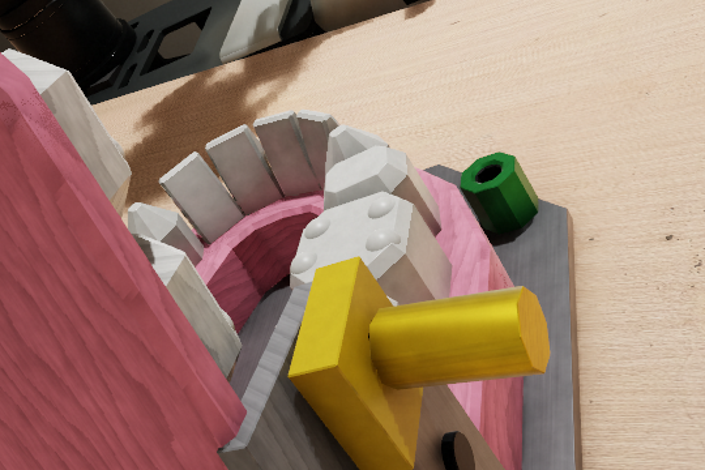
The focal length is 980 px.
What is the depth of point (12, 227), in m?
0.151
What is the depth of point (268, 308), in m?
0.388
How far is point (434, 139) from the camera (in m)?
0.431
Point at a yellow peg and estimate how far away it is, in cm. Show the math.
Pixel: (406, 351)
Opposite edges: (369, 347), (546, 328)
Size in pixels = sqrt((546 - 369)**2 + (347 - 328)**2) = 178 px
Real size ~ 3.1 cm
Depth = focal length * real size / size in pixels = 980 * 3.1 / 178 = 17.1 cm
